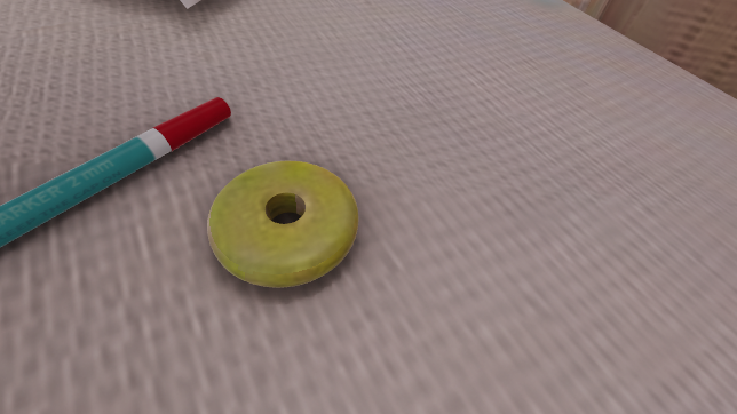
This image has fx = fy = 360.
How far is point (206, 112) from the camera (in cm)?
20.4
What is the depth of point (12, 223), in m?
0.148
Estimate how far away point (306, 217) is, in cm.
16.4
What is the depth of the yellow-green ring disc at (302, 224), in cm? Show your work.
Actual span ≈ 6.5 cm
Opposite edges: (207, 224), (358, 224)
Span in pixels = 358 − 207 = 151 px
Depth = focal length × actual span ÷ span in pixels = 360 × 6.5 ÷ 151 = 15.5 cm
